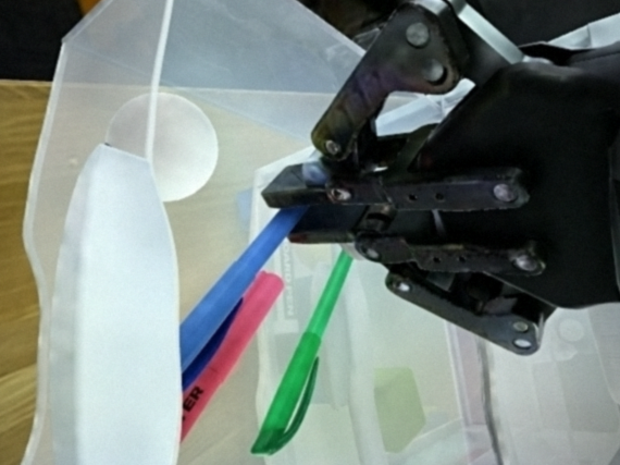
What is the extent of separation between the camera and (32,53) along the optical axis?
107.5 centimetres

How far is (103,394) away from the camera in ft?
0.29

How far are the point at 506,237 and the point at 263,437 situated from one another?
132 mm

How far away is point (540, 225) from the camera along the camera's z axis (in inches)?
5.13

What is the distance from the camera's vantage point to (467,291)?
18.2 cm

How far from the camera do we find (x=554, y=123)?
10.8cm

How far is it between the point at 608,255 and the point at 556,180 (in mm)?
27

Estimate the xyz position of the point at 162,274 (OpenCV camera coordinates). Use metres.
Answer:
(-0.033, 0.009, 0.103)

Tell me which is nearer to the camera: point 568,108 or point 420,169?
point 568,108

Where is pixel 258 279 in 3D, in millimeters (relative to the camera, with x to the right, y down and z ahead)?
(-24, 22, 218)

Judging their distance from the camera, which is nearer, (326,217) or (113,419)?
(113,419)

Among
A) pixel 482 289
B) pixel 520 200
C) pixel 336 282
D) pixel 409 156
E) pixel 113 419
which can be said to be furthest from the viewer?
pixel 336 282

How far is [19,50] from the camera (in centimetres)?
105.4

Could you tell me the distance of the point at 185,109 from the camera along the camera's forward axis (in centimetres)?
16.6

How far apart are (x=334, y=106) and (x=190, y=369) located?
3.92 inches

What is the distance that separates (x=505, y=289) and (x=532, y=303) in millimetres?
12

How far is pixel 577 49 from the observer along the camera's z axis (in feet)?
0.36
